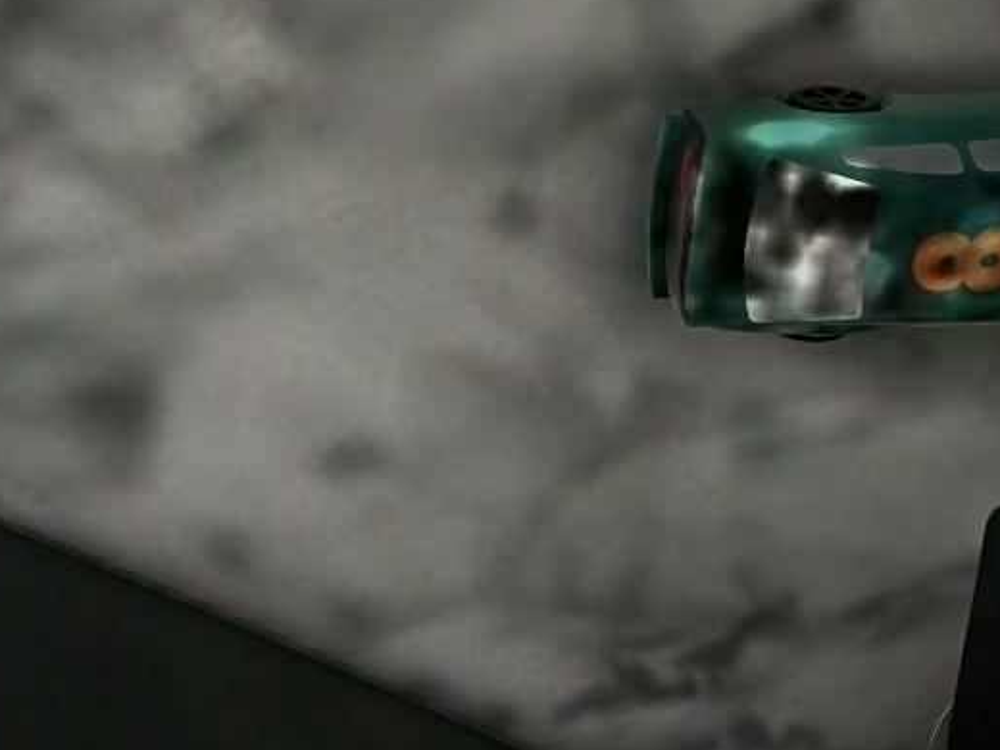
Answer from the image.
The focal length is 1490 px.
L/R of the small green toy car seen at [758, 187] w.r.t. gripper - Right
the small green toy car seen at [758, 187] along-axis distance ahead of gripper - 52 mm
